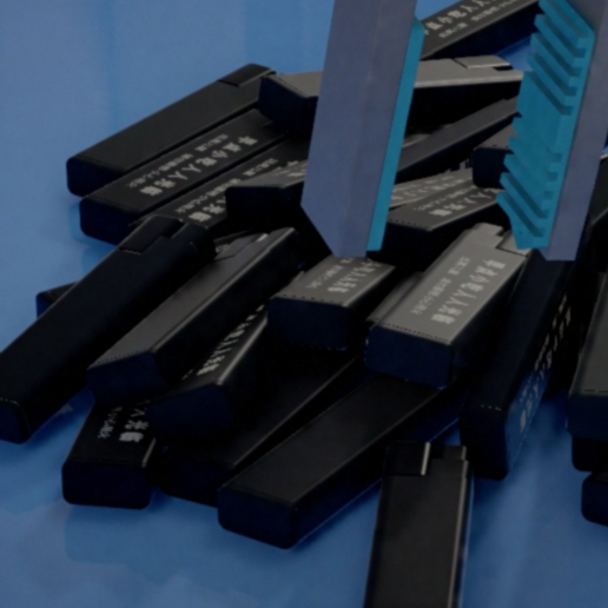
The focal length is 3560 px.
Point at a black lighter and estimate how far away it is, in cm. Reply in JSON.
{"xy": [408, 509], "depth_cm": 76.8}
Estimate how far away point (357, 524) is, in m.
0.788
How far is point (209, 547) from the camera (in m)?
0.779
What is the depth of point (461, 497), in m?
0.773
